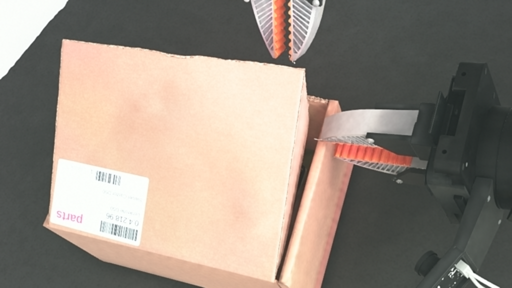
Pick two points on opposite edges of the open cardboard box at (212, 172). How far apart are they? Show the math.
Physical span ≈ 19.9 cm
Edges: (53, 153), (346, 188)
Span in the image = sqrt((346 - 53)^2 + (188 - 153)^2) = 295 px
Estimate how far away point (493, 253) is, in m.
0.444
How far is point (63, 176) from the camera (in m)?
0.435
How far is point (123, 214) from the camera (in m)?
0.420
